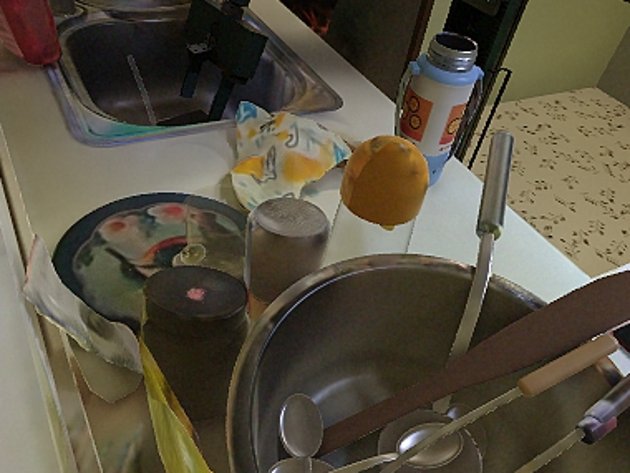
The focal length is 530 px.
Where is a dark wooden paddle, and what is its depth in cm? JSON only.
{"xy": [624, 292], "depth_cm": 37.4}
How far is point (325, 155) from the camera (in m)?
0.642
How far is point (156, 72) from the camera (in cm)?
97.6
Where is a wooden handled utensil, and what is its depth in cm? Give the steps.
Location: (589, 355)
Edge pixels: (389, 463), (616, 338)
Size in the image = sqrt((616 - 389)^2 + (463 - 338)^2) = 259 px
Real size ≈ 17.5 cm
Depth = focal length * real size / size in the image = 530 * 17.5 / 259 = 35.8 cm
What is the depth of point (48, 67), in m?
0.740
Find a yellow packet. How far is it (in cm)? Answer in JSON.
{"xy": [173, 453], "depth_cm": 24.1}
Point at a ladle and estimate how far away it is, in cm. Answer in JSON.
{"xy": [499, 178], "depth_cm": 44.9}
